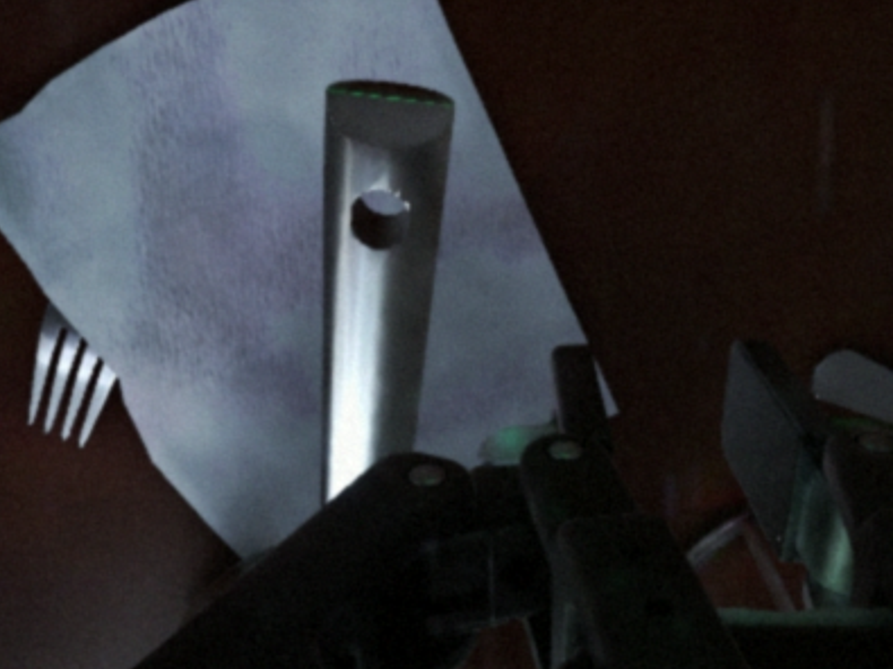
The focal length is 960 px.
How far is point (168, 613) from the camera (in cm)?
35.0
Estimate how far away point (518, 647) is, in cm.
31.9
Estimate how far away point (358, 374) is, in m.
0.200
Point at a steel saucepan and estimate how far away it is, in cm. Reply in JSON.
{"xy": [396, 285], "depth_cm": 18.7}
